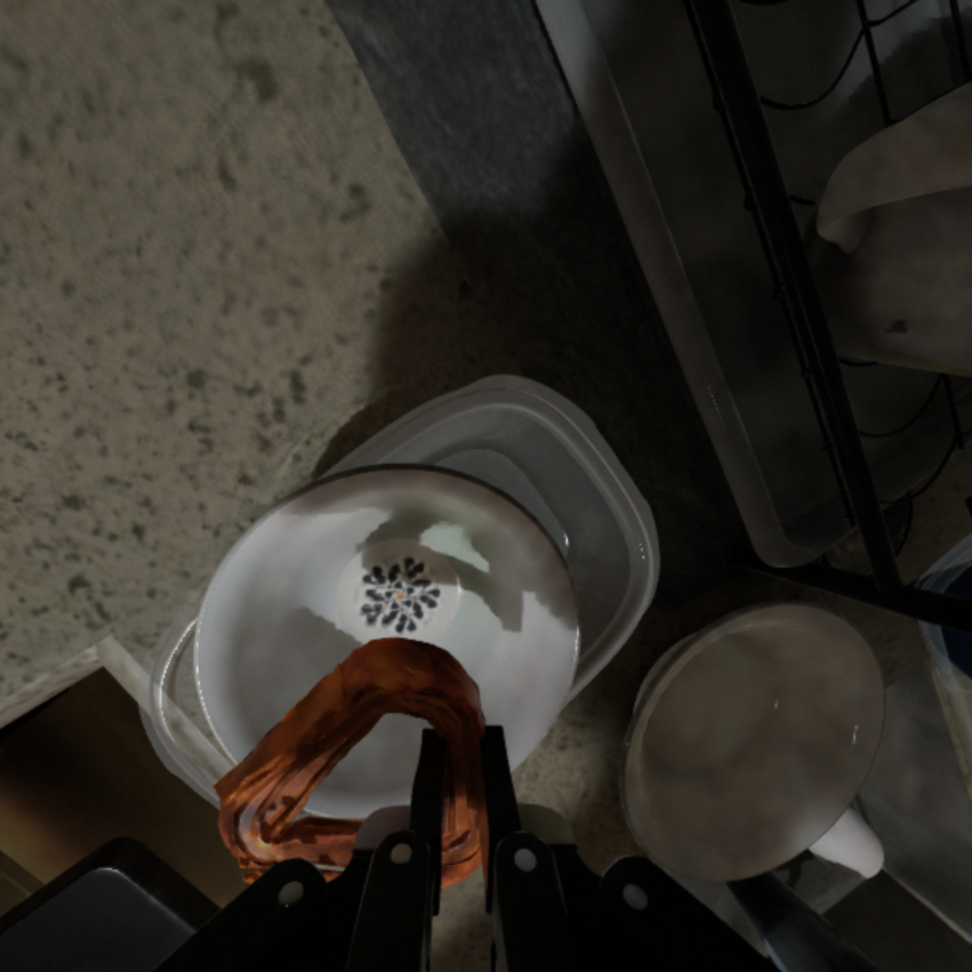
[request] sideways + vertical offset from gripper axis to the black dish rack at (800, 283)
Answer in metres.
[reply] 0.124 right and 0.155 up
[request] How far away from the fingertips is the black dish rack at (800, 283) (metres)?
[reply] 0.203
